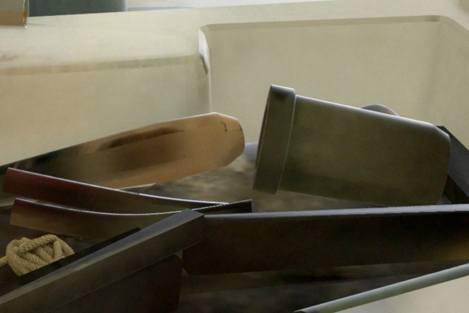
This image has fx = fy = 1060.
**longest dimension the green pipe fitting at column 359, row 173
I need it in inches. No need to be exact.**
4

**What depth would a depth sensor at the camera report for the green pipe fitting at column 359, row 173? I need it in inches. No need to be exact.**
21

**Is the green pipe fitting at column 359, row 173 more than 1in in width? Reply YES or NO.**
YES

